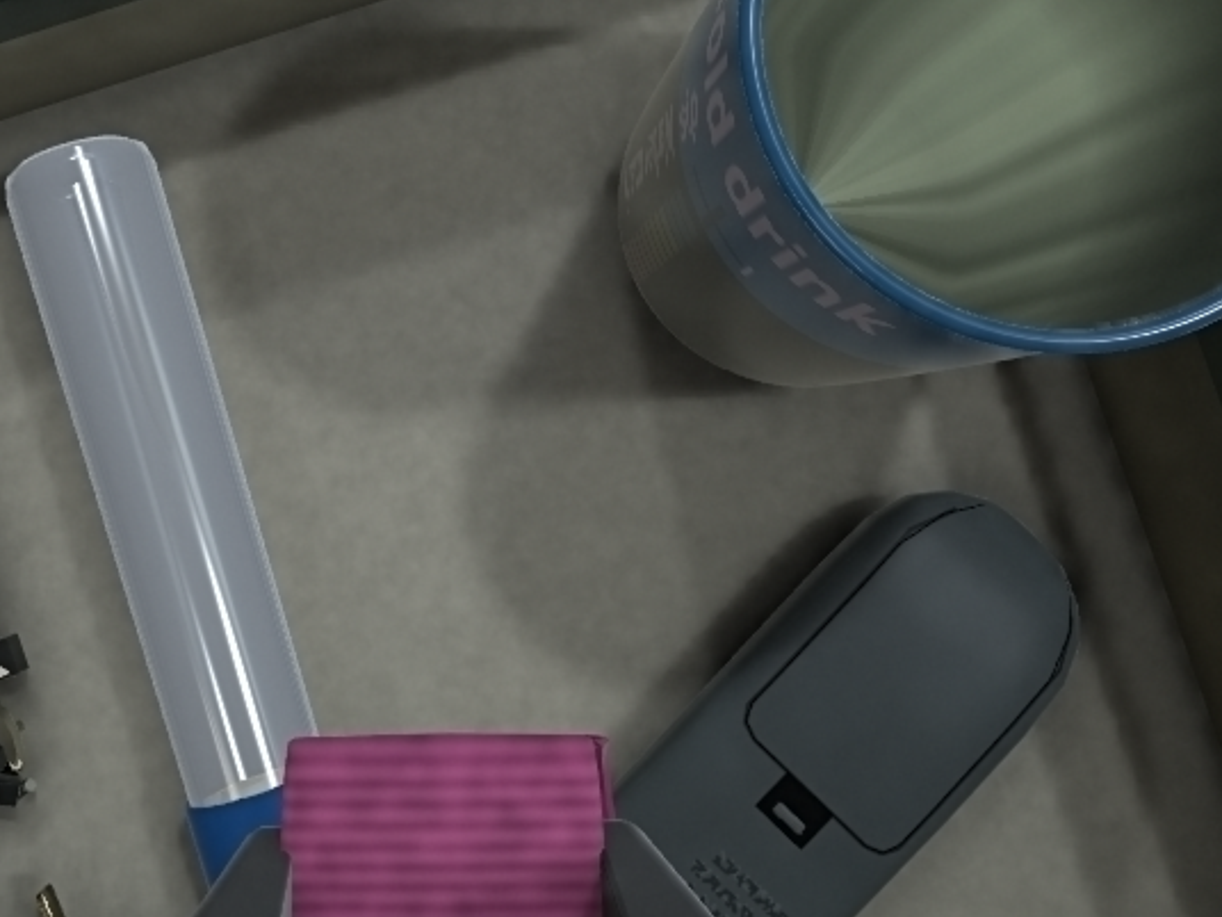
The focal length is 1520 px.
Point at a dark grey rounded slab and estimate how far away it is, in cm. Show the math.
Position in the image: (986, 648)
Edge pixels: (761, 626), (957, 810)
Apparent span = √((957 − 761)² + (810 − 626)²) = 269 px
Actual span ≈ 4.2 cm
Depth = focal length × actual span ÷ apparent span = 1520 × 4.2 ÷ 269 = 23.7 cm
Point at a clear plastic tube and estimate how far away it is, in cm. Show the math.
Position in the image: (220, 683)
Edge pixels: (68, 141), (263, 791)
Apparent span = √((263 − 68)² + (791 − 141)²) = 679 px
Actual span ≈ 11.0 cm
Depth = focal length × actual span ÷ apparent span = 1520 × 11.0 ÷ 679 = 24.6 cm
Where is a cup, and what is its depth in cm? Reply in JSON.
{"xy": [1106, 83], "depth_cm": 21.6}
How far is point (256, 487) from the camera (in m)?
0.272
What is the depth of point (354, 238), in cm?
27.6
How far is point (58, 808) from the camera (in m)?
0.267
